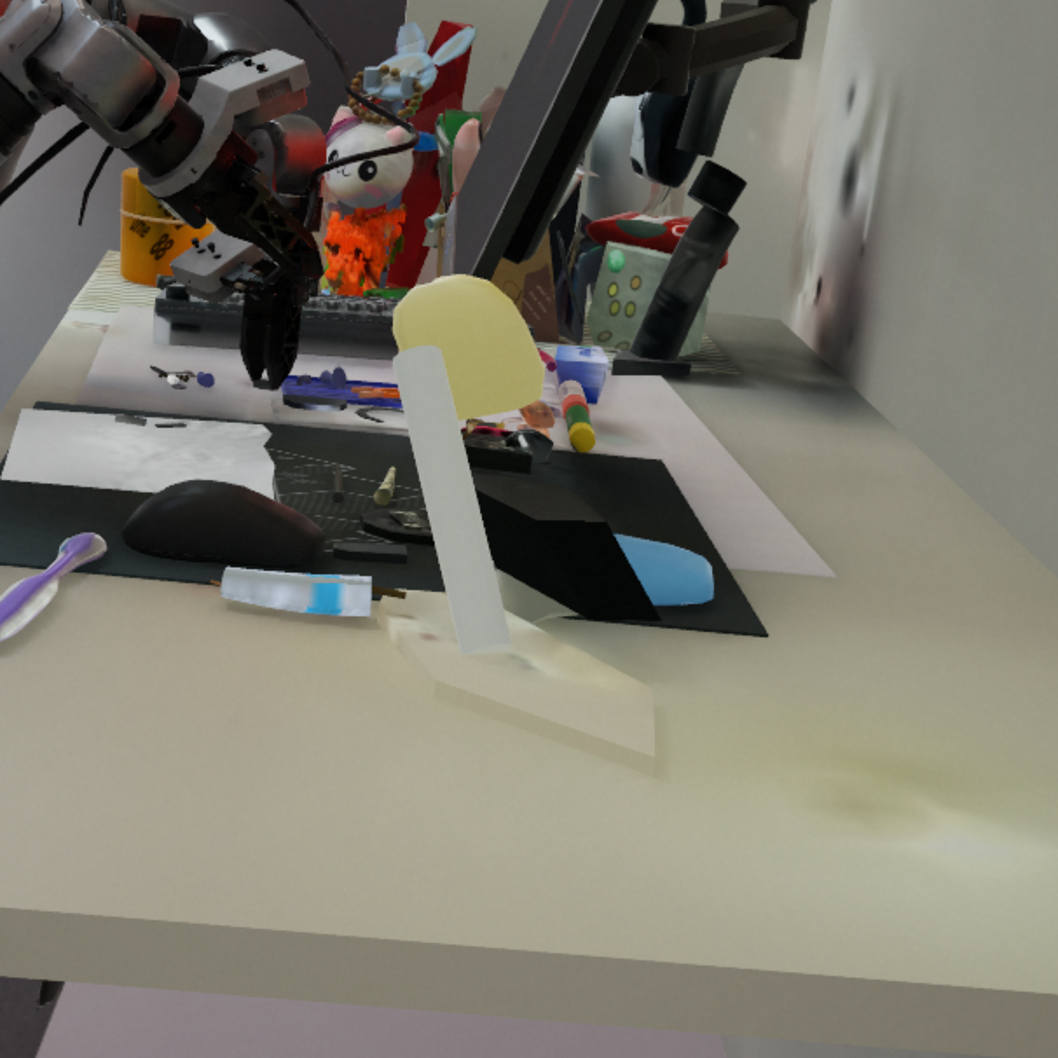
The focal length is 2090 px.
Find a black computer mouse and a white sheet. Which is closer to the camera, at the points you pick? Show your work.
Black computer mouse: pixel (185, 512), depth ≈ 125.4 cm
White sheet: pixel (42, 451), depth ≈ 146.2 cm
Comparison: 125.4 < 146.2
Answer: black computer mouse
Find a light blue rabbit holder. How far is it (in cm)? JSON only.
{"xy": [405, 58], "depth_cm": 203.3}
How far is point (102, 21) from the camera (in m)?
1.245
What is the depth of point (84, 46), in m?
1.240
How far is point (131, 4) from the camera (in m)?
1.684
